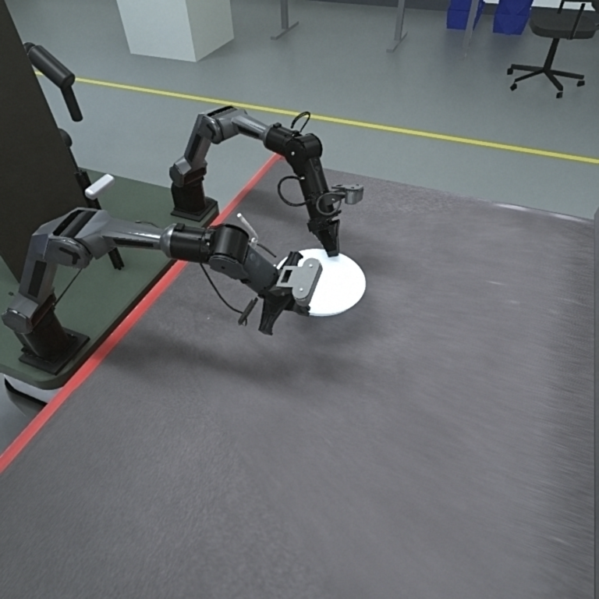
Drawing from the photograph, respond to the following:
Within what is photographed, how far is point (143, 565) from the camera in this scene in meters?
0.66

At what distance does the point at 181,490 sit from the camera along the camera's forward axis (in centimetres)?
73.6

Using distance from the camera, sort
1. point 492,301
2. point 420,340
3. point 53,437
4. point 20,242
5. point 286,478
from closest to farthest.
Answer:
1. point 286,478
2. point 53,437
3. point 420,340
4. point 492,301
5. point 20,242

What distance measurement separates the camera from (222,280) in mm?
1086

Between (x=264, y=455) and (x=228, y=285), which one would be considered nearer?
(x=264, y=455)

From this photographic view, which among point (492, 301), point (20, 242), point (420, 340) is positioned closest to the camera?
point (420, 340)

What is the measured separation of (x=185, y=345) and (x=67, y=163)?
63.7 centimetres

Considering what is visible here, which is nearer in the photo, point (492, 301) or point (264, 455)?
point (264, 455)

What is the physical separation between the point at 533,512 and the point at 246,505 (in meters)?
0.45

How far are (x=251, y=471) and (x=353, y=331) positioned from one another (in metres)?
0.36

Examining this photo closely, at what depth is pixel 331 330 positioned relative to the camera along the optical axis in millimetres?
969

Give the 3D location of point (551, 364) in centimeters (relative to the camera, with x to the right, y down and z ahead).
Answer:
(50.5, 13.0, 89.5)

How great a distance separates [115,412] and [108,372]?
0.323 ft

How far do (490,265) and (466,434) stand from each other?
1.574 ft

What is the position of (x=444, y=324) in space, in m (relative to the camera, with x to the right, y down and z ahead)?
(0.315, 0.055, 0.973)

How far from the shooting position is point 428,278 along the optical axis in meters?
1.07

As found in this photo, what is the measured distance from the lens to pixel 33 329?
0.91m

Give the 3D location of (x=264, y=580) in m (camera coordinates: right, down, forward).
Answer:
(-0.050, 0.406, 0.645)

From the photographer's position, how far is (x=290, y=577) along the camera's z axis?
64.7 cm

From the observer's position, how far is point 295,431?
0.81 metres

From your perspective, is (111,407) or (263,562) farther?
(111,407)

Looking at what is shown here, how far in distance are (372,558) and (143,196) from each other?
4.089 feet

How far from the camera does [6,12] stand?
944mm
